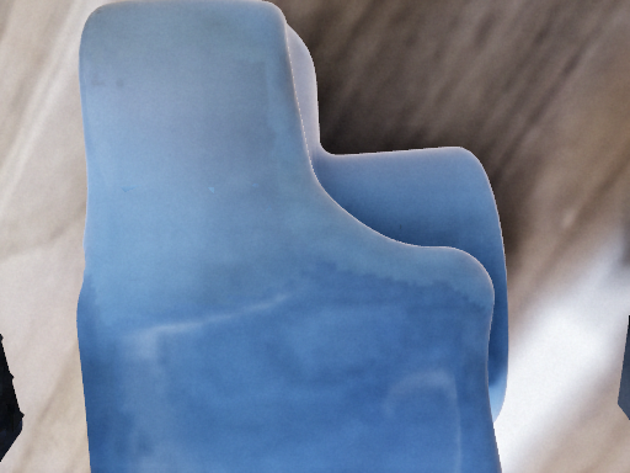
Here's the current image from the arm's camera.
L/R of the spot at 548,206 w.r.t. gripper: Right.
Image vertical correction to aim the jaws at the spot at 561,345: Down.
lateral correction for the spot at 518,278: Right.
